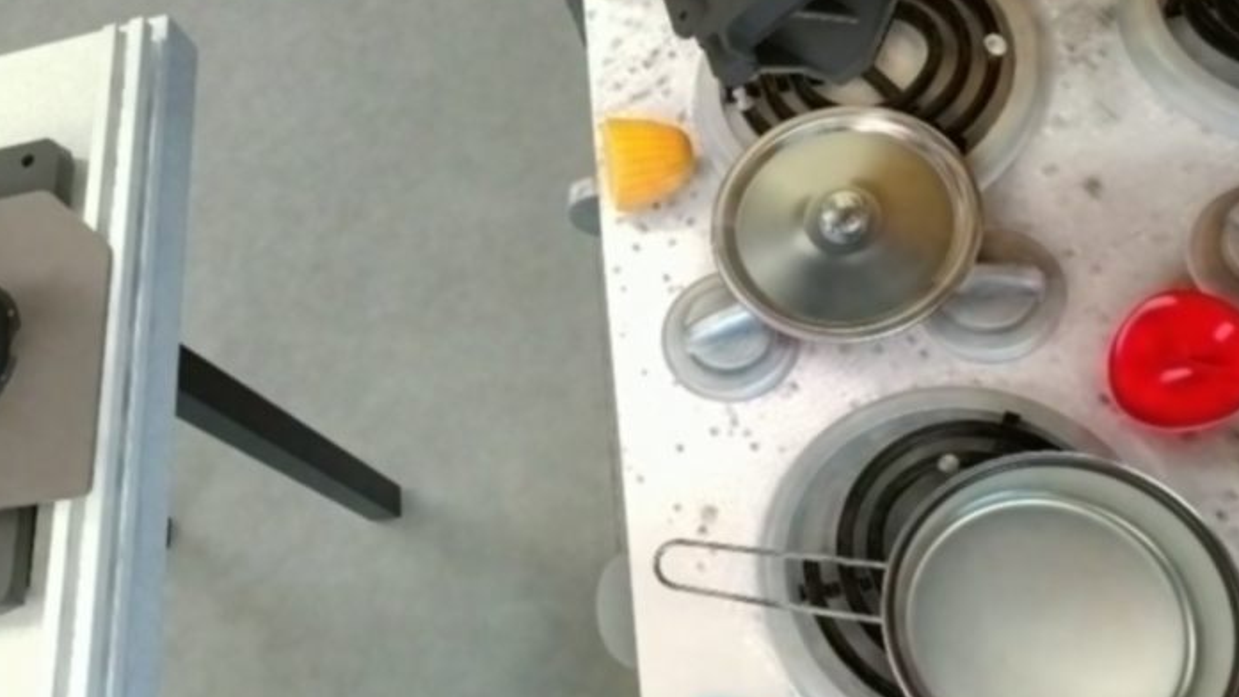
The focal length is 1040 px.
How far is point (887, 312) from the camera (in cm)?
37.3
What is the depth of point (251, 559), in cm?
110.8
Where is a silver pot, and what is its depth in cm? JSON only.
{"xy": [1101, 674], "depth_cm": 32.0}
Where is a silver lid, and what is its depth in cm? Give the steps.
Location: (806, 255)
Edge pixels: (711, 224), (983, 224)
Size in pixels = 983 − 711 = 272 px
Real size ≈ 9.7 cm
Distance = focal length × real size / size in pixels = 1040 × 9.7 / 272 = 37.1 cm
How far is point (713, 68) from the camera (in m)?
0.271
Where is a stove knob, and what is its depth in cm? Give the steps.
Location: (991, 303)
Edge pixels: (974, 332), (1022, 252)
Size in pixels = √((1022 − 974)² + (332 − 252)²) = 93 px
Real size ≈ 3.4 cm
Distance = focal length × real size / size in pixels = 1040 × 3.4 / 93 = 38.0 cm
